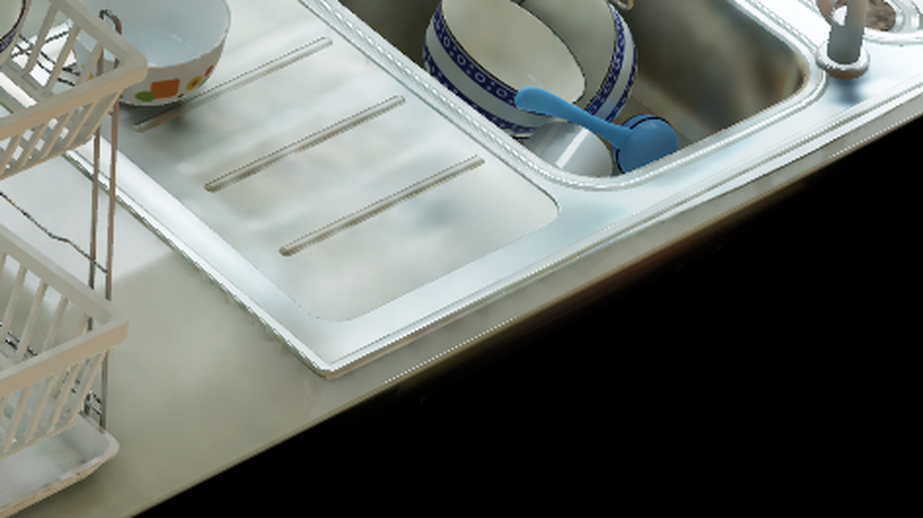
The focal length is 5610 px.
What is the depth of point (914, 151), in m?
4.94
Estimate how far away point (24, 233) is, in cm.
468.8
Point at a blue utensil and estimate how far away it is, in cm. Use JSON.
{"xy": [640, 137], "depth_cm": 499.7}
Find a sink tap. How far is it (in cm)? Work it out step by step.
Location: (832, 57)
Opposite edges: (842, 7), (842, 80)
Apparent span = 80 - 7 = 73 px
Real span ≈ 6.3 cm
Depth = focal length * real span / apparent span = 5610 * 6.3 / 73 = 484.2 cm
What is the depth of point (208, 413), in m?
4.53
